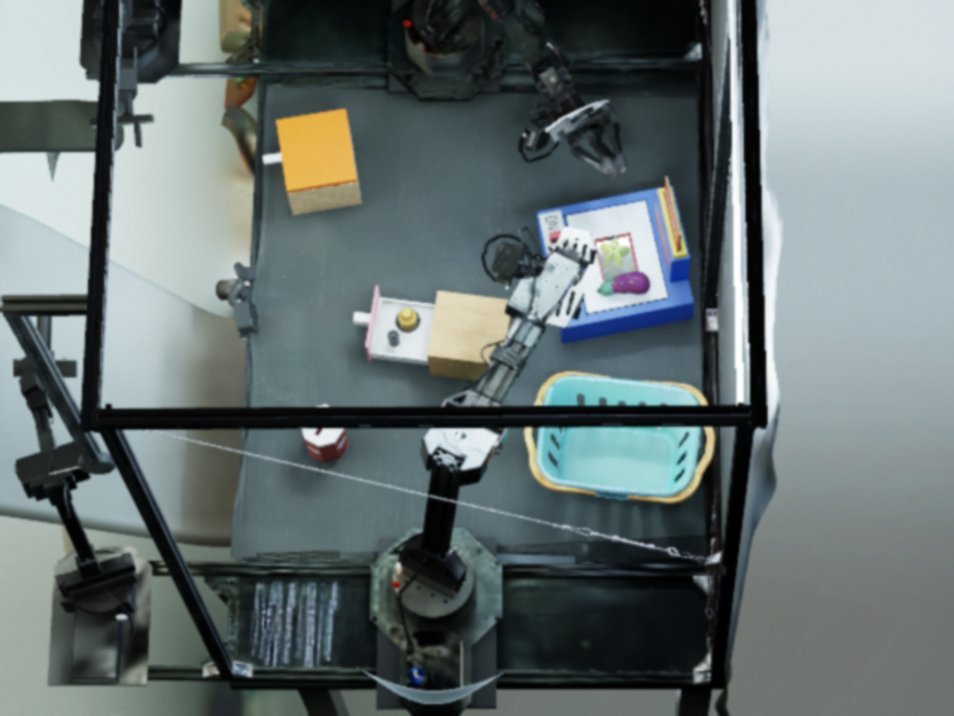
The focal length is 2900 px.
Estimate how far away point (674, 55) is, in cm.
480.8
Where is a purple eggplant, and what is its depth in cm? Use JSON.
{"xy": [608, 288], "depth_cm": 457.0}
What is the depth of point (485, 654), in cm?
445.4
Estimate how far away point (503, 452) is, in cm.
458.8
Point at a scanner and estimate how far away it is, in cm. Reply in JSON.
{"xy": [599, 321], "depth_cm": 458.0}
